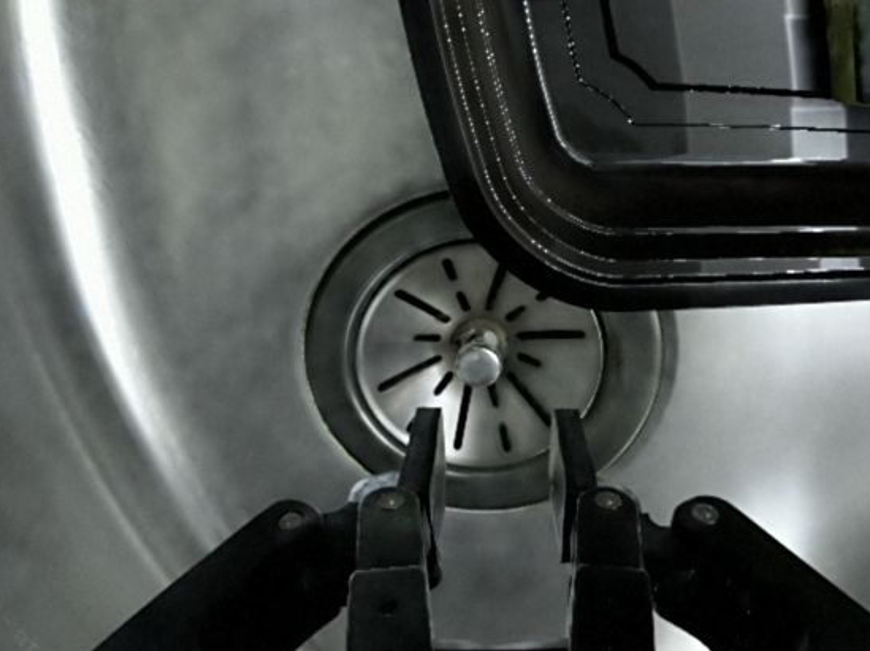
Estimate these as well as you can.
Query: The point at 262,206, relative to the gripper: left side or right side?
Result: left
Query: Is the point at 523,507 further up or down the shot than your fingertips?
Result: down
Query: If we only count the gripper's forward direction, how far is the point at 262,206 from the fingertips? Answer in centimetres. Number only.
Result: 2.4
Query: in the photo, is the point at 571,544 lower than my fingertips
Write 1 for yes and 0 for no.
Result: 1
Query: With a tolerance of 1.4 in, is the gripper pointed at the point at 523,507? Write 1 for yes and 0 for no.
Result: 0
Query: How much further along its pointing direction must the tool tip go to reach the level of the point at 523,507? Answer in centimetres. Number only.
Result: 3.1
